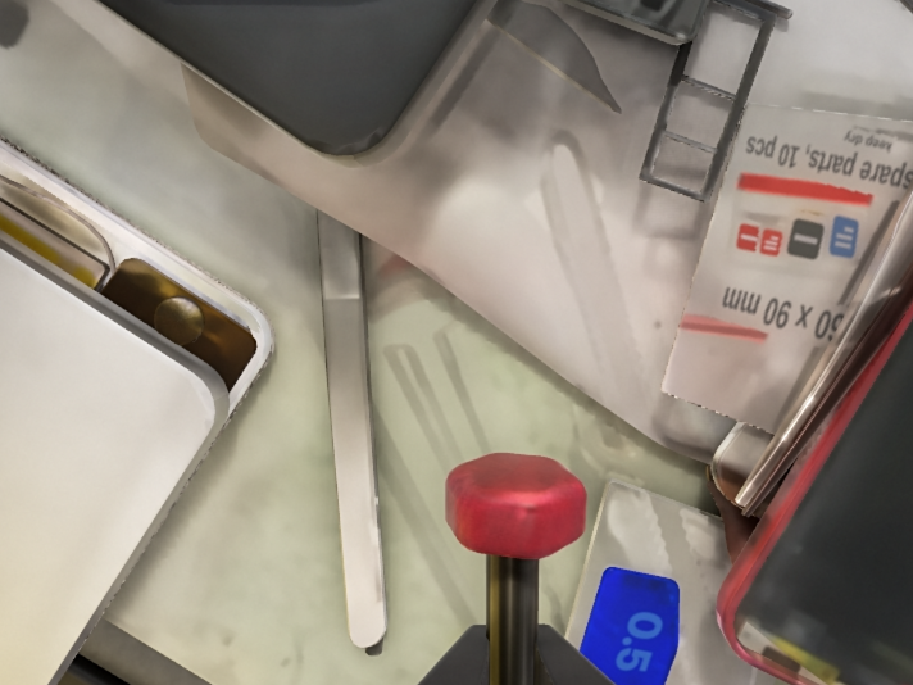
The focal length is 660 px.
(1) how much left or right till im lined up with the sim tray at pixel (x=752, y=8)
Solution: 4.6 centimetres to the right
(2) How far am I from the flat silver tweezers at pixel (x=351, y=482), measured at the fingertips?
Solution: 6.2 centimetres
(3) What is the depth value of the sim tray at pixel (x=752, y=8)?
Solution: 12.4 centimetres
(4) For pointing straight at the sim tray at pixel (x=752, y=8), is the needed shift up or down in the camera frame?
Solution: Up
